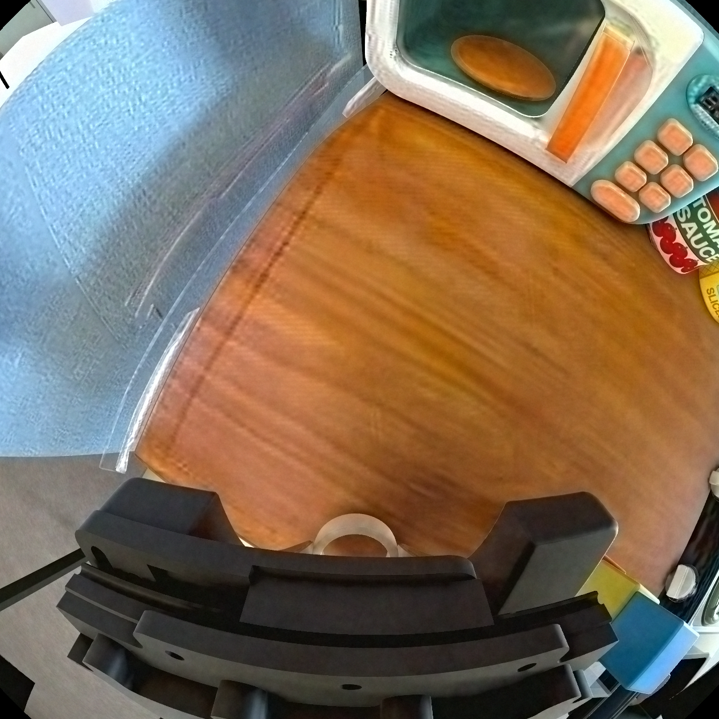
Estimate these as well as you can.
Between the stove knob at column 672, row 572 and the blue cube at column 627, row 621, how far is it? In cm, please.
20.3 centimeters

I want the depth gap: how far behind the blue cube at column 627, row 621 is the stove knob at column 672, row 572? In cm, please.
8.4 centimeters

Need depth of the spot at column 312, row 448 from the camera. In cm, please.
16.8 centimeters

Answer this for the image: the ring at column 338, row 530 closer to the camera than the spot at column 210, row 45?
Yes

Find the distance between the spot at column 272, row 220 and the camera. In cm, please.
17.9 centimeters

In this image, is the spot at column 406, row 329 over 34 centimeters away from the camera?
No

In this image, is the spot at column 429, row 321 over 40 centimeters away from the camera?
No

